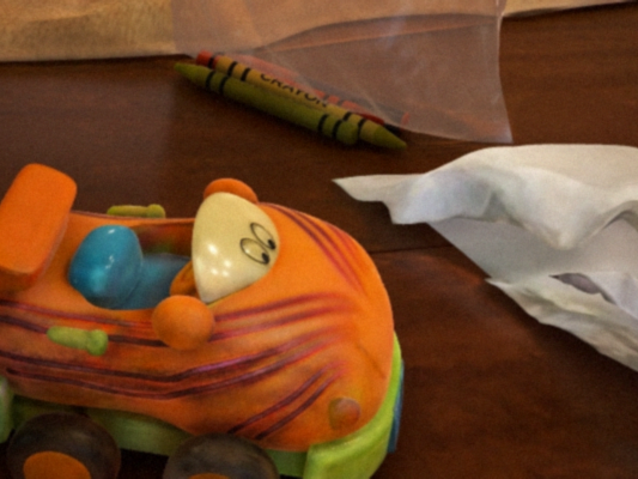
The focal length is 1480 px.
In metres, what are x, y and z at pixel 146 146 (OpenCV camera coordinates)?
(-0.064, -0.035, 0.554)

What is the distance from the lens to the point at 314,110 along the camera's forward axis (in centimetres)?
56.9

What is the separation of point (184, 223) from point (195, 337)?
5.9 centimetres

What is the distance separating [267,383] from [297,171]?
0.186 metres

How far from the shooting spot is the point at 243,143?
56.2cm

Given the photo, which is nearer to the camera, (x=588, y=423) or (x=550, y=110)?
(x=588, y=423)

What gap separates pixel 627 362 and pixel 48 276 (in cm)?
17.5

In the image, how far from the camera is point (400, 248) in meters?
0.511

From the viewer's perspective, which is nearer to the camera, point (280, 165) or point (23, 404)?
point (23, 404)

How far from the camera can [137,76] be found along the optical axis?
598 mm

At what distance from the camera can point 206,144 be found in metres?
0.559

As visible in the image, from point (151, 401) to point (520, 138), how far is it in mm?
243

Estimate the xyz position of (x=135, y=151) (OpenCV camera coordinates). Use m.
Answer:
(-0.068, -0.033, 0.550)

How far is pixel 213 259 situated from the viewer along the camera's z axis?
38.2 cm

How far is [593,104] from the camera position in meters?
0.609

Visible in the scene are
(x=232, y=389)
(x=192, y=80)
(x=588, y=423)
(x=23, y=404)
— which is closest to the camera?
(x=232, y=389)

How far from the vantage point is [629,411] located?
44.9 cm
